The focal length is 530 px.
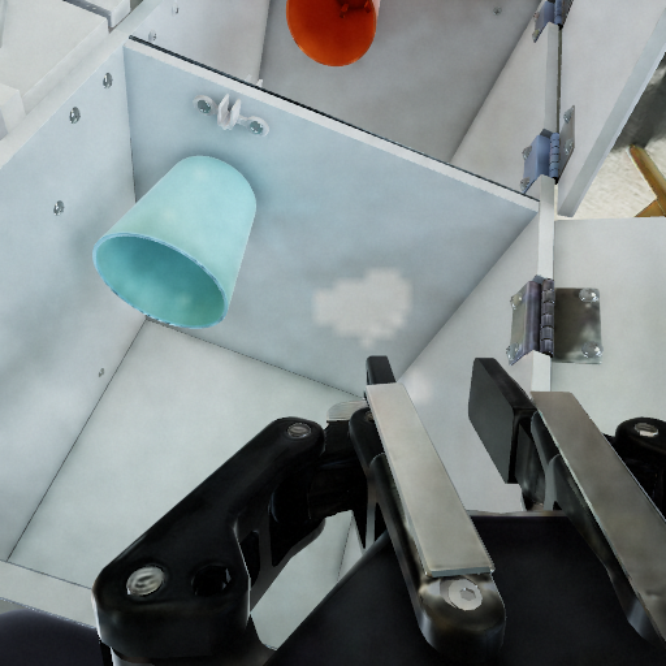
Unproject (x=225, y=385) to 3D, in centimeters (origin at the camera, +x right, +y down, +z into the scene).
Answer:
(-9.9, 4.9, 48.4)

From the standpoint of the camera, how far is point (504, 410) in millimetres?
140

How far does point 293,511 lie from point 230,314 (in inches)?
13.67

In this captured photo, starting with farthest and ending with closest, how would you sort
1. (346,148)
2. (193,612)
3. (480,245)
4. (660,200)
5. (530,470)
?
(660,200) → (480,245) → (346,148) → (530,470) → (193,612)

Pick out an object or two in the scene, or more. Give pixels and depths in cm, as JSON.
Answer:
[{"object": "light blue cup", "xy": [202, 230], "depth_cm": 27.4}]

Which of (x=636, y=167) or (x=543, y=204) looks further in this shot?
(x=636, y=167)

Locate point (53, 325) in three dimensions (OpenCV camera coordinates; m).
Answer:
(-0.166, -0.004, 0.313)

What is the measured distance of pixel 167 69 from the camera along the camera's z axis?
10.91 inches

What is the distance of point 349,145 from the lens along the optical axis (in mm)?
286

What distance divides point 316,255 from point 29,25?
19.8 cm

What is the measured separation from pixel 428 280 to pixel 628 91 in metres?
0.157

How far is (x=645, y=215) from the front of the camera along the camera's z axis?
52.73 inches

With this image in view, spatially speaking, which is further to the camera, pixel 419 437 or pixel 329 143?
pixel 329 143

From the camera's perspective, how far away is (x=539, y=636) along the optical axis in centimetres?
7.1

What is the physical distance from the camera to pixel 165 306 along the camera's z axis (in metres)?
0.323

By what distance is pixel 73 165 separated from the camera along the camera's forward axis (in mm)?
268

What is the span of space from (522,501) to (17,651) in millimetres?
157

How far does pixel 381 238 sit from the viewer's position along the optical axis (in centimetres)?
33.6
